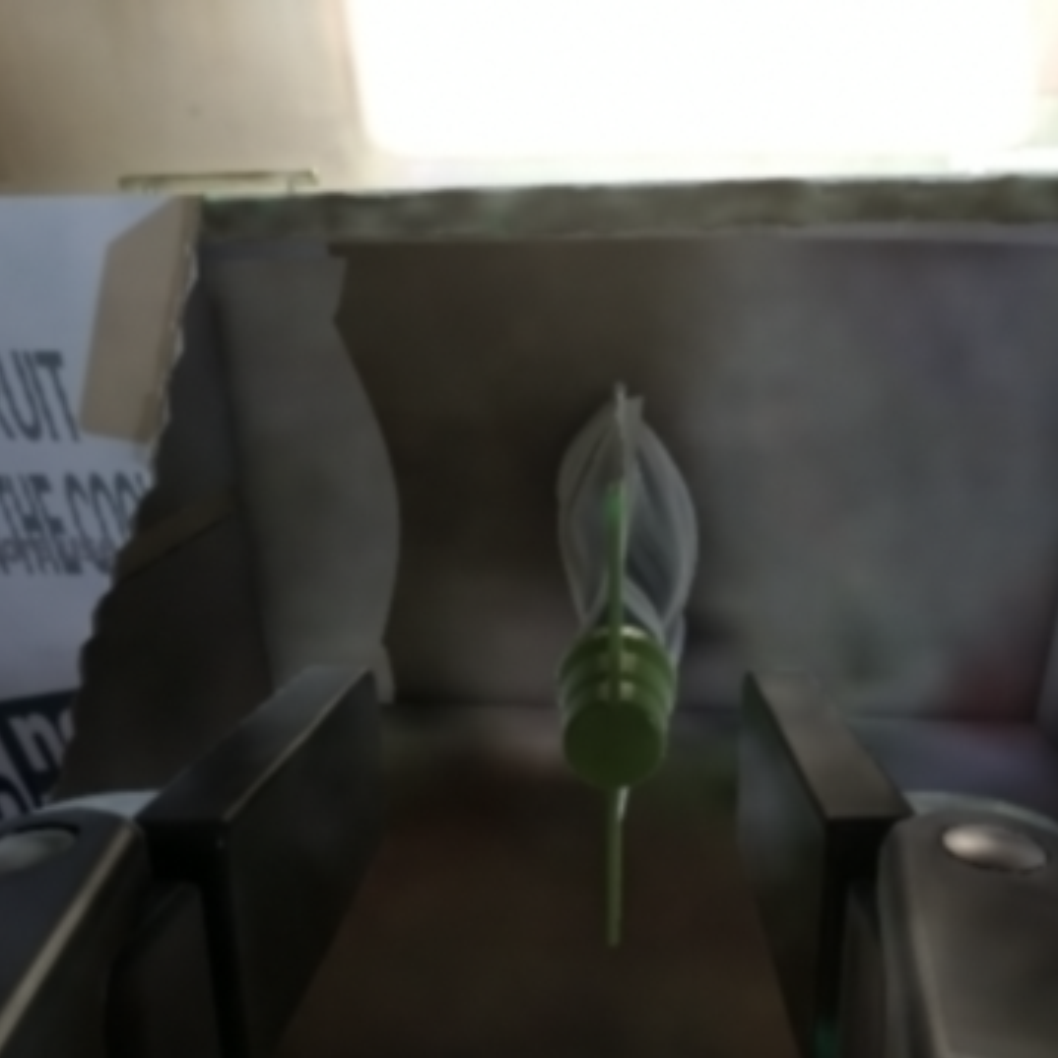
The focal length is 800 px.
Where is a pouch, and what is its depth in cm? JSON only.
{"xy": [604, 701], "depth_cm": 9.9}
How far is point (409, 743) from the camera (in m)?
0.234
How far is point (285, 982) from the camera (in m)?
0.063
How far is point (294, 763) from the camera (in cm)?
6.5
